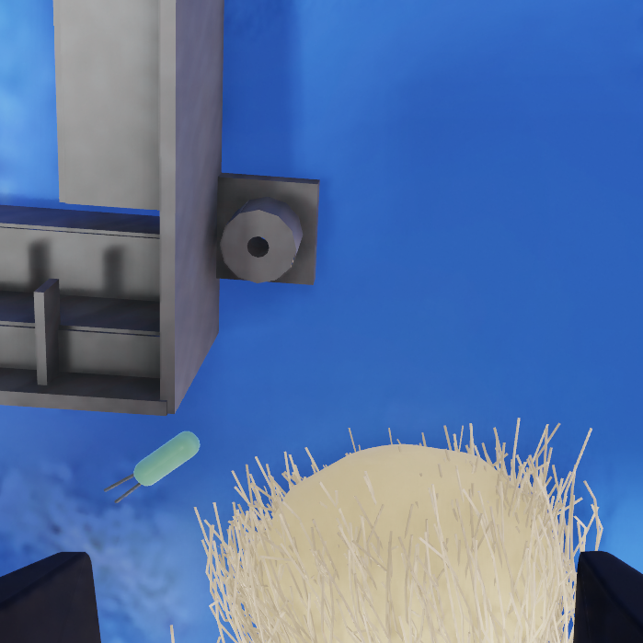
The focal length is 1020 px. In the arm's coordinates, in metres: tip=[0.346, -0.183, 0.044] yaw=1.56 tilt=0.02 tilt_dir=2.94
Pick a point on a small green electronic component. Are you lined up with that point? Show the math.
Small green electronic component: pixel (172, 459)
Where the gripper would land: (367, 372)
Offset right in the image: about -0.030 m
Offset up in the image: about -0.012 m
Image right, in the arm's axes = (cos(yaw), sin(yaw)) = (cos(1.56), sin(1.56)) = (0.011, 1.000)
Image up, in the arm's axes = (-sin(yaw), cos(yaw)) = (-1.000, 0.011)
Move = offset right * image right + offset up * image up = -0.030 * (0.011, 1.000) + (-0.012) * (-1.000, 0.011) = (0.012, -0.030) m
Target = tip + move = (0.346, -0.183) + (0.012, -0.030) = (0.358, -0.213) m
Length of the move = sqrt(0.012^2 + (-0.030)^2) = 0.032 m
Lined up (within 0.02 m)? 0.032 >= 0.02, so no
